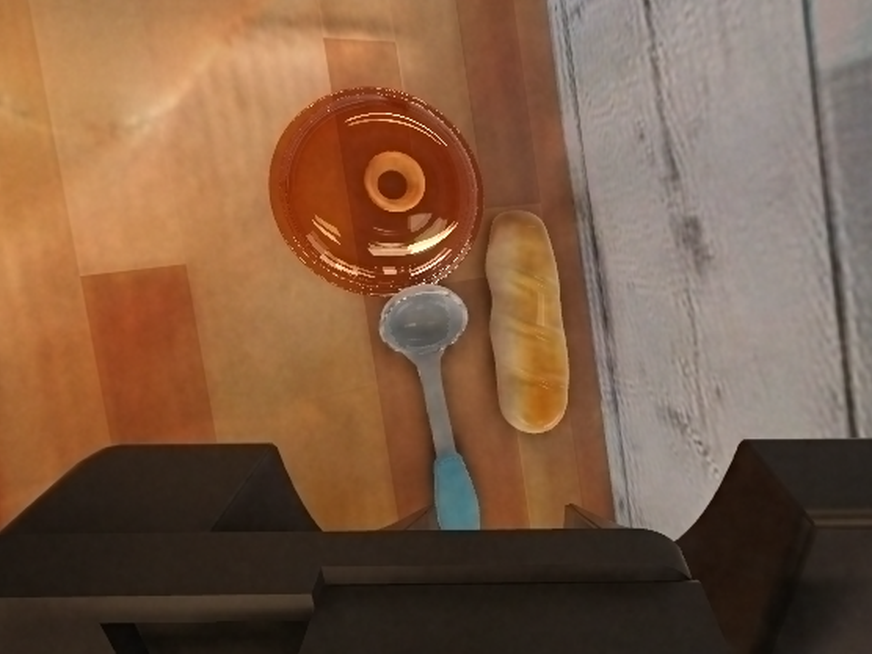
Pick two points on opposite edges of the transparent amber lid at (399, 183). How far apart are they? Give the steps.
Real size ≈ 8.5 cm
Opposite edges: (274, 219), (476, 161)
Apparent size = √((476 − 274)² + (219 − 161)²) = 210 px
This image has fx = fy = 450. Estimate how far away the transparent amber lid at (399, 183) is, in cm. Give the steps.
Distance = focal length × real size / apparent size = 450 × 8.5 / 210 = 18.2 cm
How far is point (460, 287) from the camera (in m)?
0.20
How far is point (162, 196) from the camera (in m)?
0.16
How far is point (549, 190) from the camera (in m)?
0.22
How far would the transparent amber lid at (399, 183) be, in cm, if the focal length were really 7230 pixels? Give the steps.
Distance = focal length × real size / apparent size = 7230 × 8.5 / 210 = 292.6 cm
